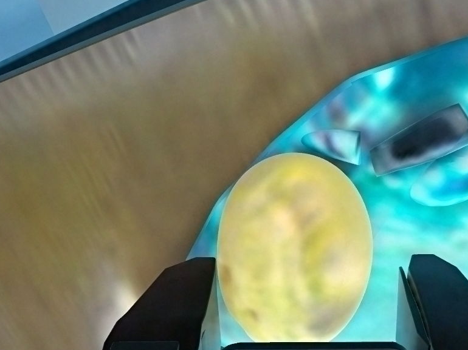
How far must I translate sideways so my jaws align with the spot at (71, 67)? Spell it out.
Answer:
six centimetres left
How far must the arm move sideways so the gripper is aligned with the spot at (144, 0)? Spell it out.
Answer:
six centimetres left
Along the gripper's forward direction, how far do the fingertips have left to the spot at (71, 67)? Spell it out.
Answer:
four centimetres
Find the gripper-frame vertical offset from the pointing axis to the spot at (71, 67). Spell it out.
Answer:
five centimetres up
